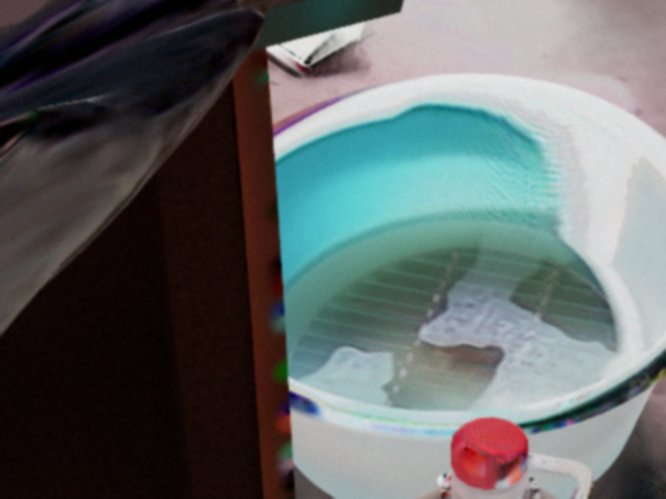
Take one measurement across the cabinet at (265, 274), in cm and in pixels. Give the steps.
True span ≈ 1.8 cm
Edge pixels: (246, 276), (281, 273)
Span in pixels = sqrt((281 - 246)^2 + (276 - 273)^2) = 35 px
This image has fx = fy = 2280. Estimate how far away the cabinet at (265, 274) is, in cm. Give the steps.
Distance from the camera = focal length * true span / span in pixels = 2280 * 1.8 / 35 = 117.3 cm
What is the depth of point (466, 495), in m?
1.280
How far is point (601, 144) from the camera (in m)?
1.811
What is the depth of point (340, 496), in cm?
168.9
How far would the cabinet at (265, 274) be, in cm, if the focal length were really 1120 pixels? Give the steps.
Distance from the camera = focal length * true span / span in pixels = 1120 * 1.8 / 35 = 57.6 cm
